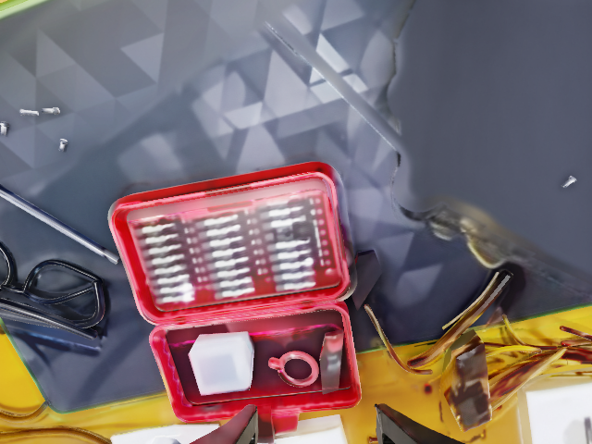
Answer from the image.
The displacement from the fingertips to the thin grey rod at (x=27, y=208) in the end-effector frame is 8.6 in to the left, 3.6 in up and 4.5 in forward.
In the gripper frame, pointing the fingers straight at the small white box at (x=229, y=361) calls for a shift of 2.5 in to the left and 1.3 in down.
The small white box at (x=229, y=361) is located 5.4 in from the end effector's fingertips.
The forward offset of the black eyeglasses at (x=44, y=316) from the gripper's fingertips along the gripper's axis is 4.6 in.
